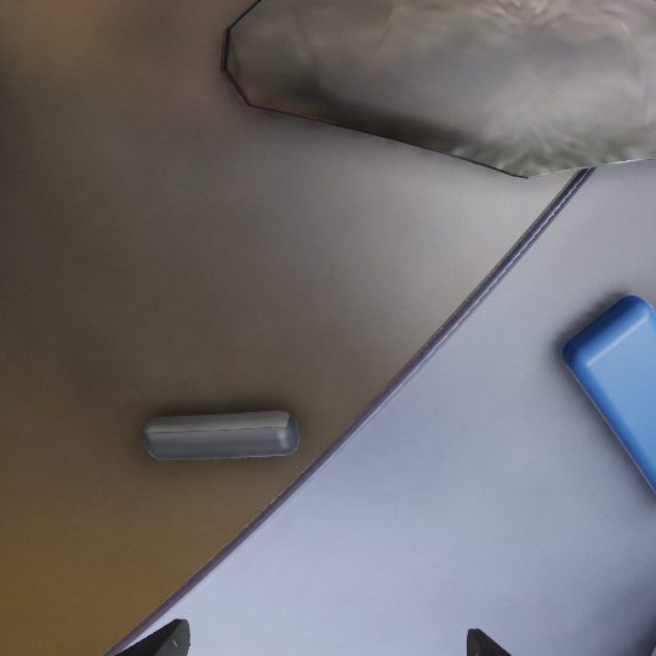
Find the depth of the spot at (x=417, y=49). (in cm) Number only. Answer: 9.2
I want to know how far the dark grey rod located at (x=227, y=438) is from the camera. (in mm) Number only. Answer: 120
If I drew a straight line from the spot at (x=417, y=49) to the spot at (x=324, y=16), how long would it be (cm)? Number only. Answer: 1.9
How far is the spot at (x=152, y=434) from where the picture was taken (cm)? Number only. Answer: 12.2
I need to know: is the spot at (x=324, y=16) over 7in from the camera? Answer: no
